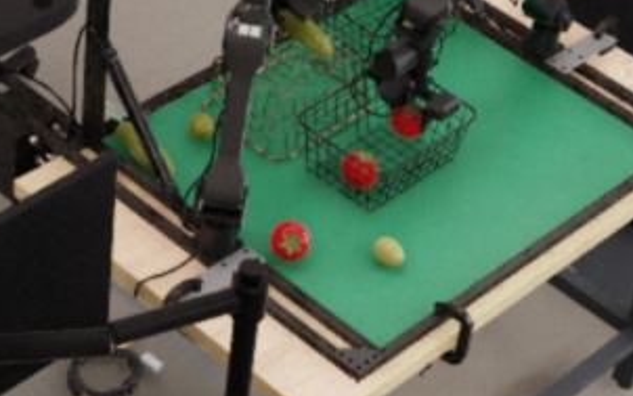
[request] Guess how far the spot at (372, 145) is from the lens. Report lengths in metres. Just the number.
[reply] 4.00
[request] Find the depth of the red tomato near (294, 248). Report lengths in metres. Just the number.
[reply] 3.69
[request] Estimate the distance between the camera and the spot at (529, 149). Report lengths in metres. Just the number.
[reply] 4.04
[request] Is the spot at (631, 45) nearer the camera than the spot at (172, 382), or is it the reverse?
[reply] spot at (172, 382)
